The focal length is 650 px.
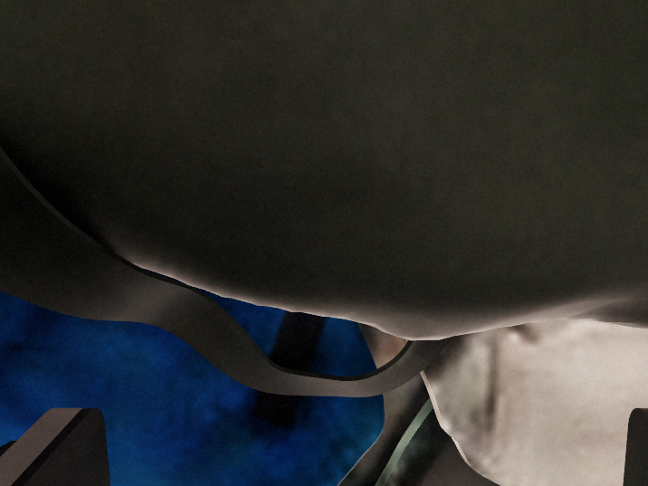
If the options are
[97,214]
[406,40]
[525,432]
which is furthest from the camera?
[525,432]

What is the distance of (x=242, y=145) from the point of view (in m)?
0.087

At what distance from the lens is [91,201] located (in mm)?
101

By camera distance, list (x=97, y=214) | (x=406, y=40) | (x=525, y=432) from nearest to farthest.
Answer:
1. (x=406, y=40)
2. (x=97, y=214)
3. (x=525, y=432)

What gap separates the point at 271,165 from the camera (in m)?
0.085

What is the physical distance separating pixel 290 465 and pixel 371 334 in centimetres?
3.7

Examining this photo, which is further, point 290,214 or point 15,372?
point 15,372

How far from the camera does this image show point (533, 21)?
0.079 meters

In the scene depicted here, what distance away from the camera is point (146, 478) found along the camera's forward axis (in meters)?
0.164

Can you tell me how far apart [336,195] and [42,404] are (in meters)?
0.112

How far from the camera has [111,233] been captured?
0.345 feet

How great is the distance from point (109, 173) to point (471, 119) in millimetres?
53

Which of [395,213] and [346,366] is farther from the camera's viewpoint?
[346,366]

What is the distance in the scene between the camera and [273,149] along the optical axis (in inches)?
3.33

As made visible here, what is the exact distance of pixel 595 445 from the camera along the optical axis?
5.58 inches

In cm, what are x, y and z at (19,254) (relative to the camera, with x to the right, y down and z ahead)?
(-4.9, 0.2, 10.8)

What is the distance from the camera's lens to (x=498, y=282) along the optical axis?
84 millimetres

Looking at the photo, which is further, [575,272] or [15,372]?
[15,372]

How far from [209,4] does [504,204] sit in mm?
46

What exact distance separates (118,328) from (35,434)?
61 mm

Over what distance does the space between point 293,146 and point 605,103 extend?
0.040 metres

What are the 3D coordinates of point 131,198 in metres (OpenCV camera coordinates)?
(-0.028, -0.006, 0.096)

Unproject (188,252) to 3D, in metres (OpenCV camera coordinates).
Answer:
(-0.020, 0.001, 0.096)
